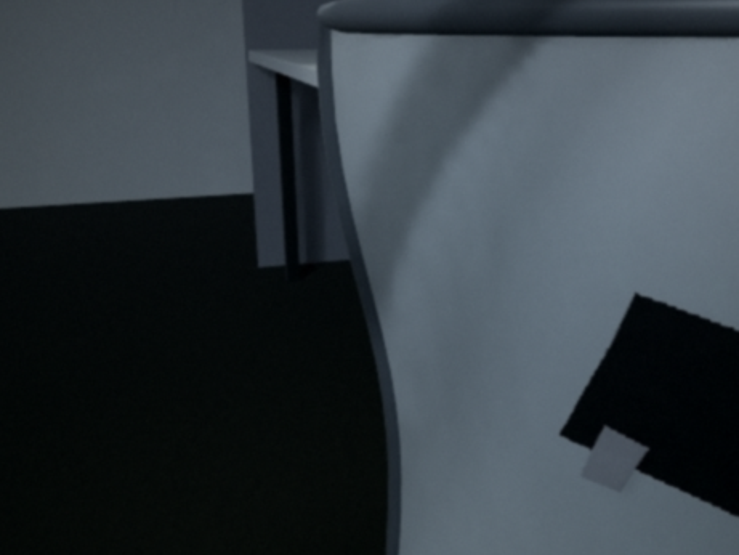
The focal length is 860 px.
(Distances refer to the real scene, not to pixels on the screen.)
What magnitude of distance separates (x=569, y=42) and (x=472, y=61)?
6.0 cm

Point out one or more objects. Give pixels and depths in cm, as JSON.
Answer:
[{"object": "black rectangular slab", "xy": [722, 448], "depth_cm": 42.3}]

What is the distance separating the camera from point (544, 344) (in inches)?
18.63

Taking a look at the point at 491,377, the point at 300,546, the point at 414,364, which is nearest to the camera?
the point at 491,377

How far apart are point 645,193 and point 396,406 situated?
0.364 meters

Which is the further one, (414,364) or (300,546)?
(300,546)

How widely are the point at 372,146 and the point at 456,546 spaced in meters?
0.311

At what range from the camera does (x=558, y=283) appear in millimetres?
441

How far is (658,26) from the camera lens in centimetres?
34.5

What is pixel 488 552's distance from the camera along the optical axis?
0.609 metres

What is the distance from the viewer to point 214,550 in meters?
1.707

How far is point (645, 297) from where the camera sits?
1.329 ft

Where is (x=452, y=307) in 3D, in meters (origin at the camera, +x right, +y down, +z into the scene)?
(0.052, 0.018, 0.529)

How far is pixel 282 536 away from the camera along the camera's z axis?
5.723 ft

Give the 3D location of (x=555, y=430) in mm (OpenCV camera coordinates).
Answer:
(110, 91, 504)

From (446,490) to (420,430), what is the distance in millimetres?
49

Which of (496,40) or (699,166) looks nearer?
(699,166)

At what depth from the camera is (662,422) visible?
43.9 centimetres
